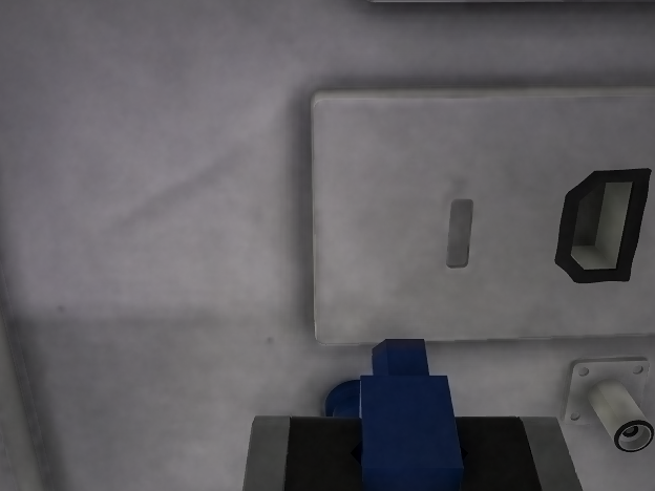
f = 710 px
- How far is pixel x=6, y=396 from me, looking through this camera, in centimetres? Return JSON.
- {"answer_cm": 14.4}
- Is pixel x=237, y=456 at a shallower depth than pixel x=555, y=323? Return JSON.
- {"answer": false}
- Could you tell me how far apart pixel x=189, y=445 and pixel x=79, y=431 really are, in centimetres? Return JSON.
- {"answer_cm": 2.4}
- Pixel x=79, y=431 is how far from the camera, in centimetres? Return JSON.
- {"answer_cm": 15.9}
